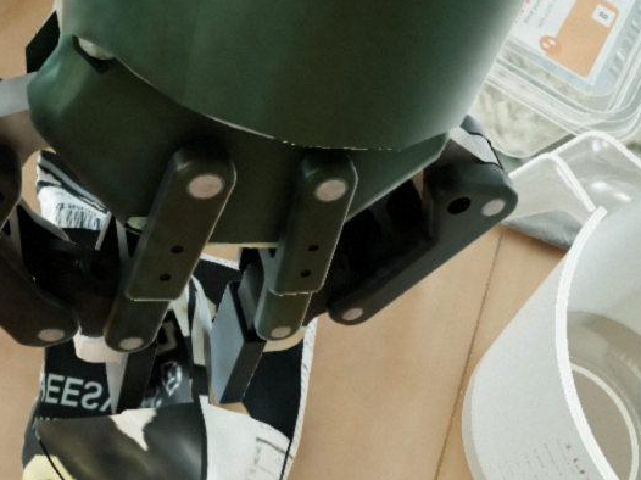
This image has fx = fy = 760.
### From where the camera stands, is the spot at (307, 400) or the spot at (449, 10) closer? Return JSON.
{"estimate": "spot at (449, 10)"}

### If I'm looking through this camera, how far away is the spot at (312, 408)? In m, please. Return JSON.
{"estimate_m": 0.316}

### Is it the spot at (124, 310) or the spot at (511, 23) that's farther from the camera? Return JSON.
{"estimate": "spot at (124, 310)"}

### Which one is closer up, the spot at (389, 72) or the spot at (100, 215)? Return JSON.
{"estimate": "spot at (389, 72)"}

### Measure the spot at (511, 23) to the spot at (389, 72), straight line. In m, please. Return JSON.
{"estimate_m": 0.024}

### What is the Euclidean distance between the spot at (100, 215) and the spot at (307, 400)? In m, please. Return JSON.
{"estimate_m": 0.135}

